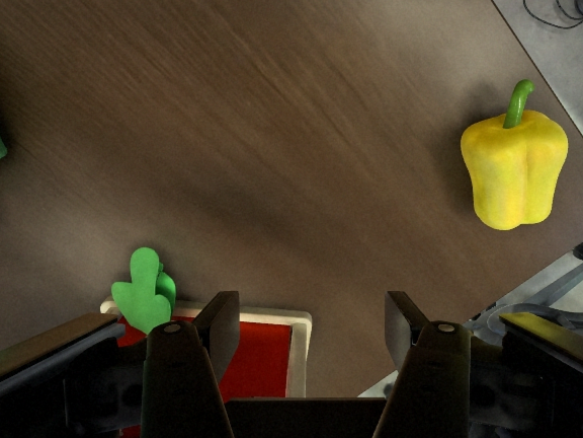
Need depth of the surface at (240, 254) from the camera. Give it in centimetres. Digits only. 23.6
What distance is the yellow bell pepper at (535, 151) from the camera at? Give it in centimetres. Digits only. 15.4
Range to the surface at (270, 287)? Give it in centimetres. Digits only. 24.5
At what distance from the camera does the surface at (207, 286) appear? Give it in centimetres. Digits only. 24.7
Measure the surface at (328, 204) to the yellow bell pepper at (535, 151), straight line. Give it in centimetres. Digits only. 11.3
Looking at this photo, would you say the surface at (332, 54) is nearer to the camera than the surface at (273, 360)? Yes.
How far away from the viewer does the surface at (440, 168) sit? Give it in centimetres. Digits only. 20.4
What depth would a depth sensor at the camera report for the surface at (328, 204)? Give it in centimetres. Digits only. 21.8
